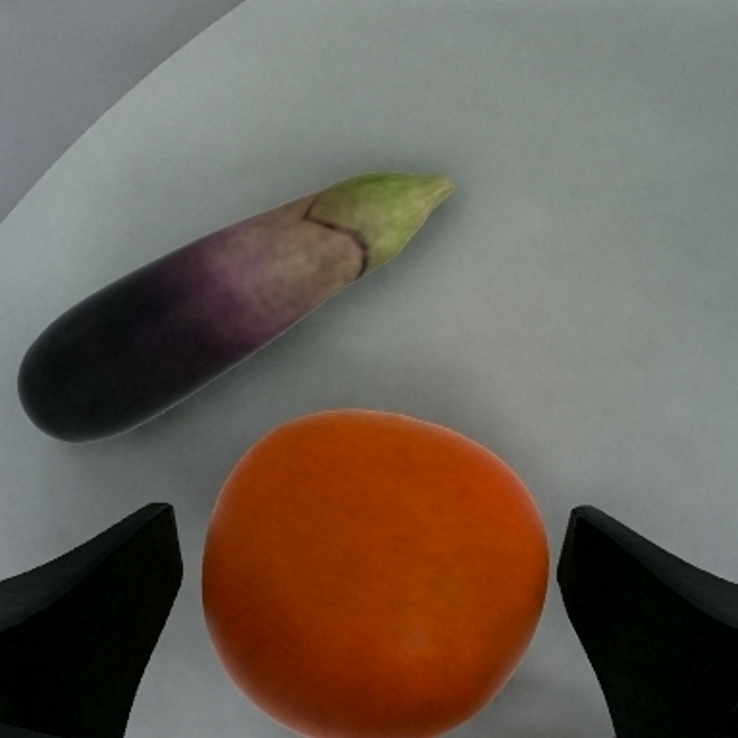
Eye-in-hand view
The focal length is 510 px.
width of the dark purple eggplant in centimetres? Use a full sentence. The true width of the dark purple eggplant is 3.7 cm.
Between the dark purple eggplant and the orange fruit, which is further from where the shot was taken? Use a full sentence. Of the orange fruit and the dark purple eggplant, the more distant from the viewpoint is the dark purple eggplant.
